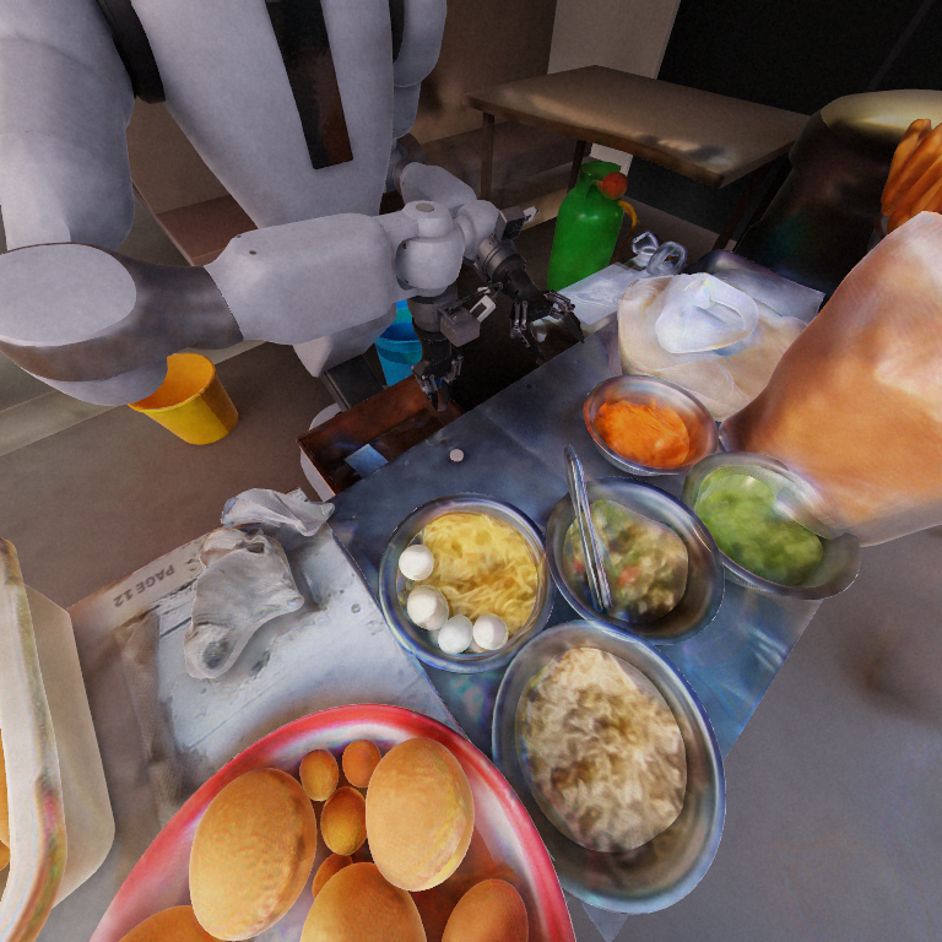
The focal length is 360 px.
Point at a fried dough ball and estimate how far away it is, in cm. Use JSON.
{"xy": [254, 824], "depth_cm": 27.8}
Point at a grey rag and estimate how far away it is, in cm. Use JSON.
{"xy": [259, 569], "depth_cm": 41.2}
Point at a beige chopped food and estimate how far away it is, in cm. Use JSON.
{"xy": [573, 729], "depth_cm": 40.8}
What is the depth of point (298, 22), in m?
0.385
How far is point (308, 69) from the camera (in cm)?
41.3
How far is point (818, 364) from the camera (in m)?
0.475
